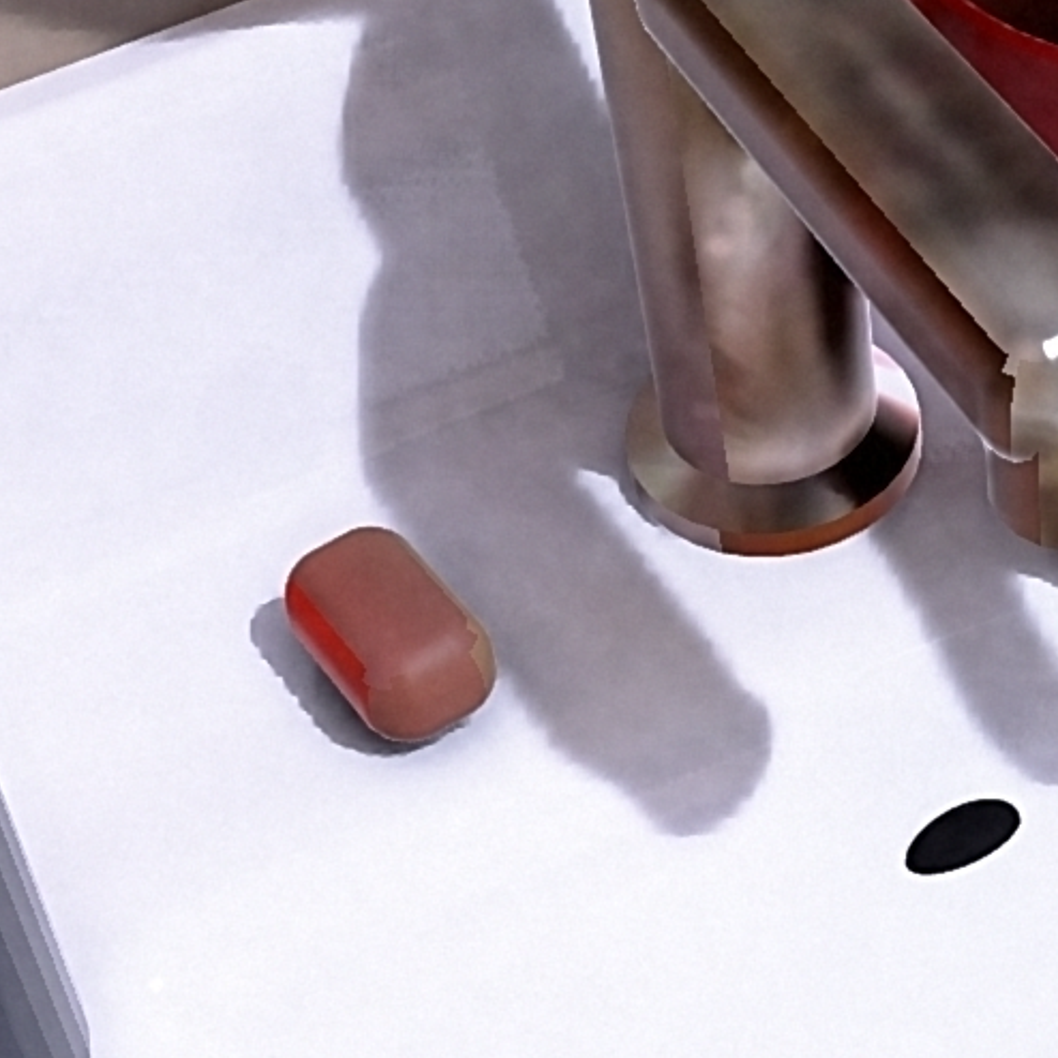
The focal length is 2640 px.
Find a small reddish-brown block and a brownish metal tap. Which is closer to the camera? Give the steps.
Small reddish-brown block: at (386, 617), depth ≈ 38.1 cm
Brownish metal tap: at (817, 144), depth ≈ 29.9 cm
Compare the depths: 29.9 < 38.1
Closer: brownish metal tap
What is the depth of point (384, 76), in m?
0.407
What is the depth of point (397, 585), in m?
0.385
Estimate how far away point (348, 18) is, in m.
0.404
